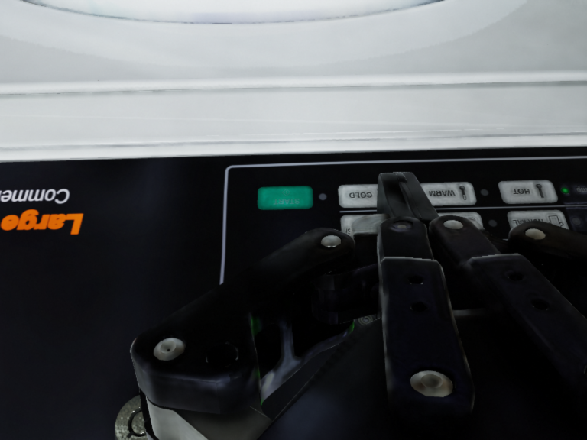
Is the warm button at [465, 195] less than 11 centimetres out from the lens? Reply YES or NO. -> NO
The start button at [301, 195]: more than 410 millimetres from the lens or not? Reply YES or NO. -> NO
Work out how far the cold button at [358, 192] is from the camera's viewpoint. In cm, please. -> approximately 21.5 centimetres
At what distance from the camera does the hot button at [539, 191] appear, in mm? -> approximately 214 millimetres
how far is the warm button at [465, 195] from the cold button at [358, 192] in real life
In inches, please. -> approximately 1.8 inches
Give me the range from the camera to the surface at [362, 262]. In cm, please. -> approximately 12.2 centimetres
